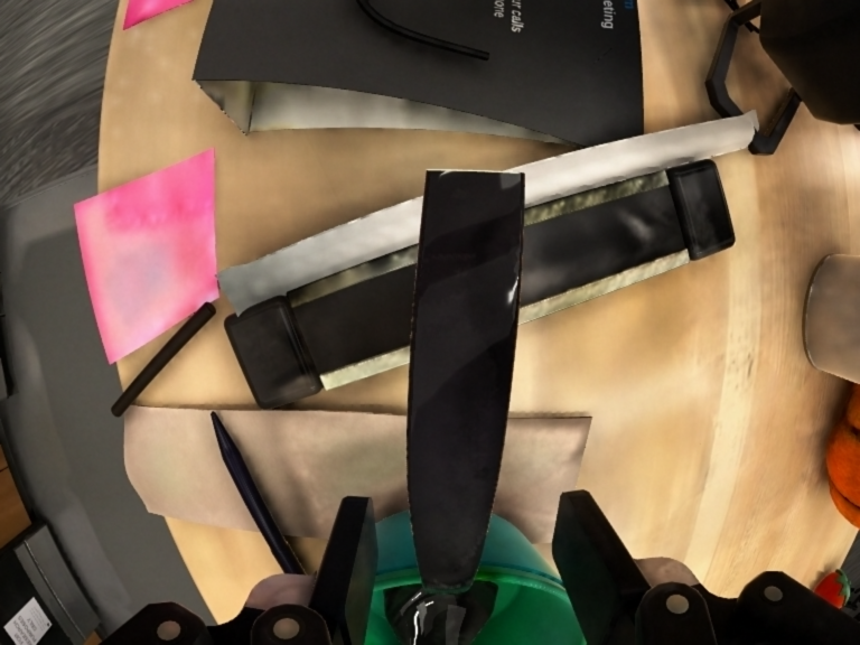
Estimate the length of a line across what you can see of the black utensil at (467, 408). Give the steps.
True size ~ 2.2 cm
Endpoints: (407, 404), (508, 412)
Size in the image = sqrt((508 - 407)**2 + (412 - 404)**2) = 101 px
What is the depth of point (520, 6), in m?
0.118
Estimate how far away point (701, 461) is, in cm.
17.4
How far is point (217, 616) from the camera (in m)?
0.186
